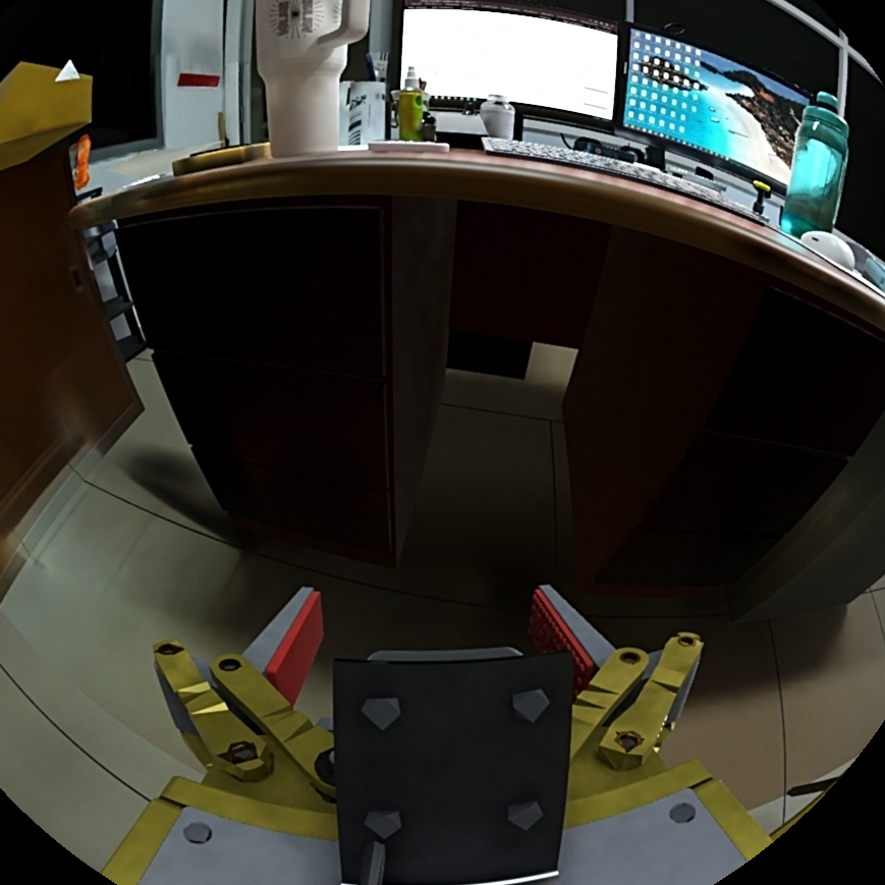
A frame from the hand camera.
Left of the end effector or right of it, where's the point at (311, 65)? Answer: Left
In your own frame, how far and which ways do you need to move to touch the point at (508, 157), in millimetres? Answer: Right: 89 mm / up: 337 mm / forward: 166 mm
How should I move, left or right, to get my gripper in line with the point at (276, 106)? Answer: Left
vertical distance from gripper axis to the point at (311, 65) (end-effector frame), in millimetres? Answer: Up: 396 mm
